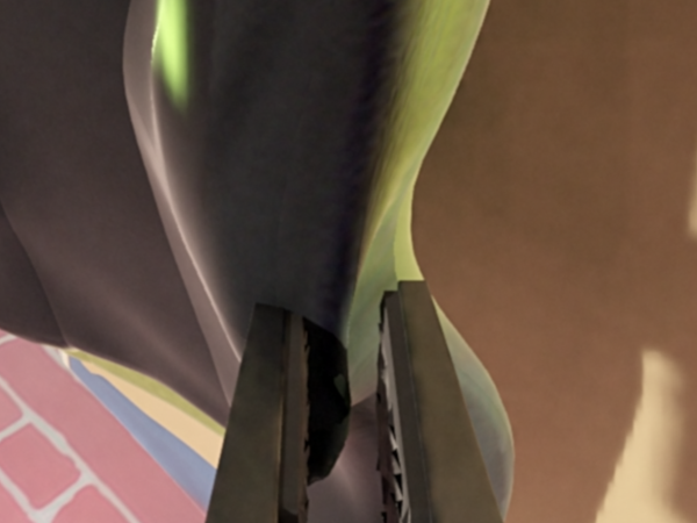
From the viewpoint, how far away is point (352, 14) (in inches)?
4.35

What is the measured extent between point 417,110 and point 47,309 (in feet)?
0.68

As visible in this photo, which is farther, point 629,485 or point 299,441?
point 629,485

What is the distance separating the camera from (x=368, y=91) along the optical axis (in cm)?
11.6

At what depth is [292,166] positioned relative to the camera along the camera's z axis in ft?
0.39

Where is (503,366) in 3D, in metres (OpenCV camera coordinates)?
(0.045, 0.030, 0.284)

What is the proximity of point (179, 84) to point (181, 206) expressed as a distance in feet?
0.06

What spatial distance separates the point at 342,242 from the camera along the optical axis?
0.12 meters

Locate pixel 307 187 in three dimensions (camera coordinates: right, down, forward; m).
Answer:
(-0.005, -0.009, 0.119)

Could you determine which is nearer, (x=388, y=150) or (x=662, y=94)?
(x=388, y=150)

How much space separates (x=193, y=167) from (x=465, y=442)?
0.171 ft

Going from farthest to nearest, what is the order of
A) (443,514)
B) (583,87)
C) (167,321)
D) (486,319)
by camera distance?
1. (486,319)
2. (167,321)
3. (583,87)
4. (443,514)

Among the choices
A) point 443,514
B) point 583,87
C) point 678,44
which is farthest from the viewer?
point 583,87

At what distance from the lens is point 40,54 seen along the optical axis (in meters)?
0.21

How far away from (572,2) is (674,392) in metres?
0.10

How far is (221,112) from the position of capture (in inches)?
4.77

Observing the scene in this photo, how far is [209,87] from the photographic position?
0.402ft

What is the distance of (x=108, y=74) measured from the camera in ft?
0.62

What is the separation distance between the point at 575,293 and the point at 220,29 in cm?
15.3

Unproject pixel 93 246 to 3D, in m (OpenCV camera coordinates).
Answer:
(-0.065, -0.004, 0.246)

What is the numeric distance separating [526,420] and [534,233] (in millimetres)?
65

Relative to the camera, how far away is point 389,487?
0.12 metres

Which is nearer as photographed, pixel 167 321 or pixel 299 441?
pixel 299 441
